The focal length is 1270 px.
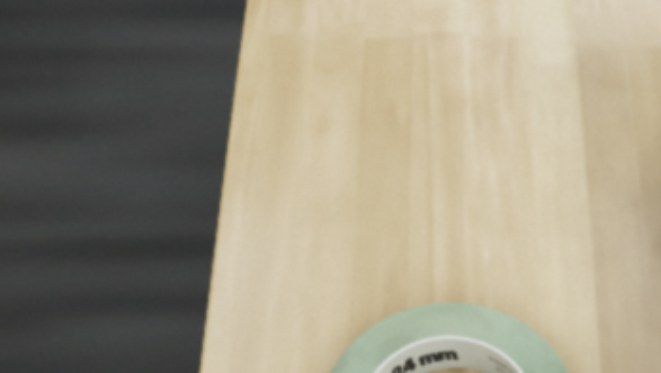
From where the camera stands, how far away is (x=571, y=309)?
0.590 m

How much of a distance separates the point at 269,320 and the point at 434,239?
0.289 ft

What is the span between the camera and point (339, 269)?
61.7cm

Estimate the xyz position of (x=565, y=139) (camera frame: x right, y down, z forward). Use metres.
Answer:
(0.120, -0.024, 0.647)

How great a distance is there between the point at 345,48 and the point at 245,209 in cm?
11.4

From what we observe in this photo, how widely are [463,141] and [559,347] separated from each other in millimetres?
128

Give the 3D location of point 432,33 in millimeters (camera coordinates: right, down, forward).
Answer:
(56, -84, 699)

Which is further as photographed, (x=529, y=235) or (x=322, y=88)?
(x=322, y=88)

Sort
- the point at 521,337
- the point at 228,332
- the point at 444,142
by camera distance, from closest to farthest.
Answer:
1. the point at 521,337
2. the point at 228,332
3. the point at 444,142

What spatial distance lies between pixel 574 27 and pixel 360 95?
0.409ft

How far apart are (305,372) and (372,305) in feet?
0.146

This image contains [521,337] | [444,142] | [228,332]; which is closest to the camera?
[521,337]

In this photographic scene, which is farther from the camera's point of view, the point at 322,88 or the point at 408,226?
the point at 322,88

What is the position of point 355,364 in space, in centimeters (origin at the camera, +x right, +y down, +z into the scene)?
(1.1, 7.8, 56.1)

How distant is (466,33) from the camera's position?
69.6 centimetres

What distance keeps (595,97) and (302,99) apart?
0.155 meters

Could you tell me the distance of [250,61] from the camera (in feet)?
2.299

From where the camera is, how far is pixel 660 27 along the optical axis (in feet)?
2.243

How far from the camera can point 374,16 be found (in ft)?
2.332

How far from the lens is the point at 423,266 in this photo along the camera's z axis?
613 millimetres

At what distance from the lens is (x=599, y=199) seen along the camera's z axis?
24.54 inches

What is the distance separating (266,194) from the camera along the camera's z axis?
2.127 ft
